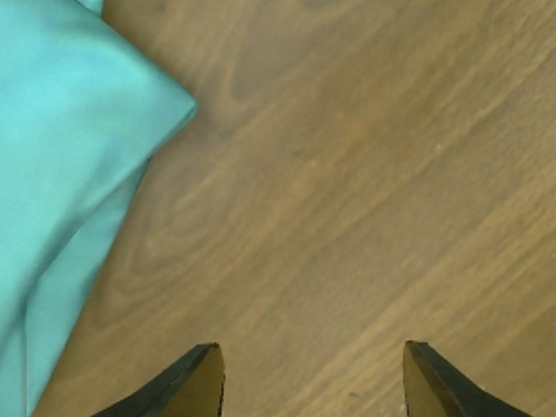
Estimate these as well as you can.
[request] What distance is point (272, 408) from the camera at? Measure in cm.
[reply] It's 25.4 cm away.
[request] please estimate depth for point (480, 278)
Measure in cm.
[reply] Around 22.2 cm.
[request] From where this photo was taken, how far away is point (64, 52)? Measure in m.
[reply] Roughly 0.204 m from the viewpoint.
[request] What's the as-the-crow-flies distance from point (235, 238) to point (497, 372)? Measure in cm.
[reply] My estimate is 11.1 cm.
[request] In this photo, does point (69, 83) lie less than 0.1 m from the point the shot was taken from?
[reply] no
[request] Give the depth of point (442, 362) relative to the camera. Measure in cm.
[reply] Somewhere near 12.3 cm.
